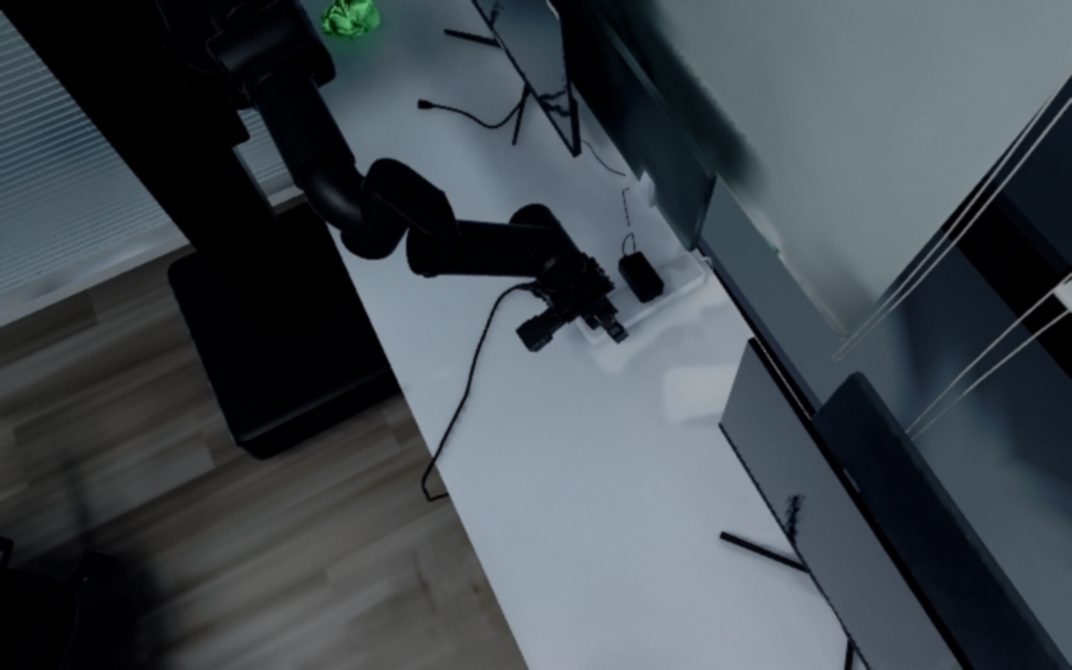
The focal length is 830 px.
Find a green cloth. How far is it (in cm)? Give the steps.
Location: (345, 18)
Opposite edges: (321, 20), (379, 20)
Apparent span = 379 − 321 = 58 px
Physical span ≈ 12.4 cm
Depth = focal length × physical span / apparent span = 830 × 12.4 / 58 = 177.4 cm
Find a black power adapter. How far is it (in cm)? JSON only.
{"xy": [628, 264], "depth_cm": 147.7}
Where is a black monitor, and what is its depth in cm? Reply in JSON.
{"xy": [814, 483], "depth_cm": 99.8}
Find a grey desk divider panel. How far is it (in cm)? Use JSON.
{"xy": [637, 137], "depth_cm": 153.1}
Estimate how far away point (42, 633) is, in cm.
156.6
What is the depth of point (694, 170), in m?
1.368
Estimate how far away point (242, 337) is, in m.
2.080
